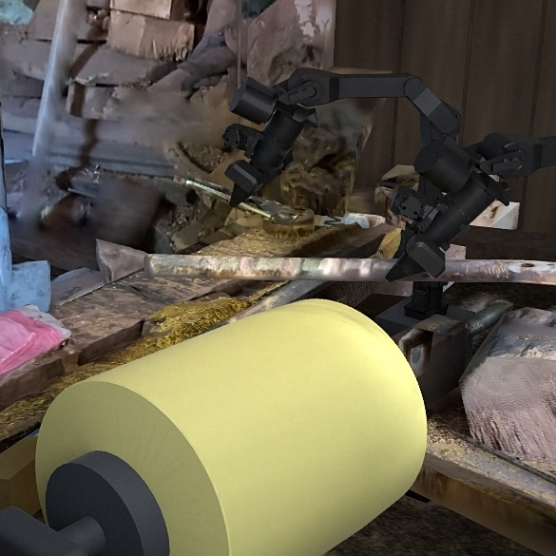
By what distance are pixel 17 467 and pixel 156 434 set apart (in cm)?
39.2

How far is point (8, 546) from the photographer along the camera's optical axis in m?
1.322

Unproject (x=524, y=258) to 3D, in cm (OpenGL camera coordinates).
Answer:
(57.3, 4.4, -274.3)

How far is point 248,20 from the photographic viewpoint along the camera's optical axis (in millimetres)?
2746

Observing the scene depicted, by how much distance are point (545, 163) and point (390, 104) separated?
1.798 meters

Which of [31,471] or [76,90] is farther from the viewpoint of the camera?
[76,90]

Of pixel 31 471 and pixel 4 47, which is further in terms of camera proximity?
pixel 4 47

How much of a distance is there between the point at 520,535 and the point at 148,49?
1740mm

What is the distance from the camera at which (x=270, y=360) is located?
1475mm

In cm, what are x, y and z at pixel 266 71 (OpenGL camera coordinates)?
(-2.8, 51.2, -292.4)

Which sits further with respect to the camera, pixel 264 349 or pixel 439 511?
pixel 439 511

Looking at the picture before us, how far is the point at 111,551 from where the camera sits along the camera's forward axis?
1.385 metres

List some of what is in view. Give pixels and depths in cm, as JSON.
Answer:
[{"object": "mottled wooden bar", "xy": [341, 271], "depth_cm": 179.5}, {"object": "pink cloth", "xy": [28, 332], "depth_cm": 203.5}, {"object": "rough block", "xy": [538, 382], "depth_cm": 170.2}, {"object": "shovel", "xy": [20, 278], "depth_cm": 300.0}]

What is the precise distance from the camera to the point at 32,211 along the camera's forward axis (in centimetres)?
328.9

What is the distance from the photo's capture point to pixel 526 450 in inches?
68.72

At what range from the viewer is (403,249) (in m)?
1.812

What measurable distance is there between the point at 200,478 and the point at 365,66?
235.2 centimetres

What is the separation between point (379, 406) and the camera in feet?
5.043
